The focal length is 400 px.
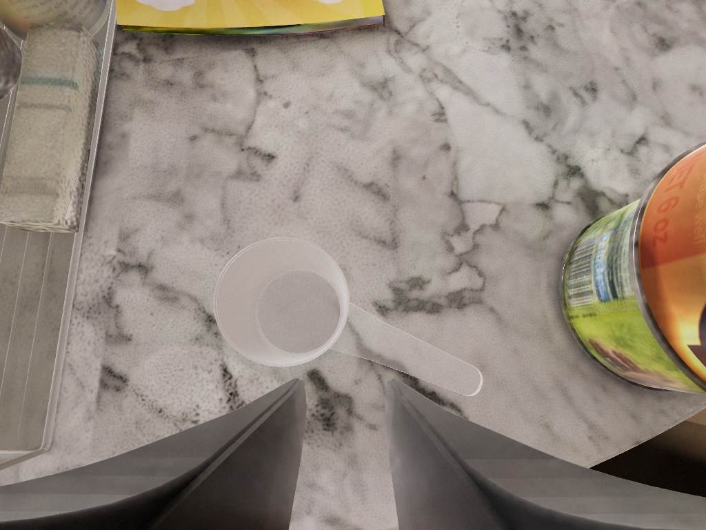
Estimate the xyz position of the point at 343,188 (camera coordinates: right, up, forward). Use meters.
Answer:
(-0.005, 0.038, 0.199)

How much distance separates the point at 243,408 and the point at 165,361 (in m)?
0.134

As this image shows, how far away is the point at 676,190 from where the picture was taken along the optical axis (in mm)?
107

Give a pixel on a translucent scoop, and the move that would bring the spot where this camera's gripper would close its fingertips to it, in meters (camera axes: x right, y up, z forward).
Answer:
(254, 301), offset (-0.044, 0.016, 0.080)

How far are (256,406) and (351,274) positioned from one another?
4.88 inches

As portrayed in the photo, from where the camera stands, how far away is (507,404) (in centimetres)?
17.9

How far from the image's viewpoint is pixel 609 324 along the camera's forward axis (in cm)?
15.7

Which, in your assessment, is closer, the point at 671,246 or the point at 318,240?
the point at 671,246

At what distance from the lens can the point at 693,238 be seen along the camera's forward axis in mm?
97

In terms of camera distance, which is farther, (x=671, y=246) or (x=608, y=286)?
(x=608, y=286)

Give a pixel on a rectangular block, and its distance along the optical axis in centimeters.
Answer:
(76, 199), 18.7 centimeters

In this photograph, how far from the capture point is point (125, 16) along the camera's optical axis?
0.625ft

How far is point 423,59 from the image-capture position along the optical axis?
8.38 inches

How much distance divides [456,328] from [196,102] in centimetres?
17.2

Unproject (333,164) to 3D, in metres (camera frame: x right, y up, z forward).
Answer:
(-0.010, 0.050, 0.201)

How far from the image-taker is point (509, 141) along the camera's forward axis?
0.204 meters

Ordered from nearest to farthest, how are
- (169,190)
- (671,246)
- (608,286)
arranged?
1. (671,246)
2. (608,286)
3. (169,190)

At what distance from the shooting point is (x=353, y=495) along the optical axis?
0.173 m

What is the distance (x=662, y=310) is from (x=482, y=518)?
104 mm
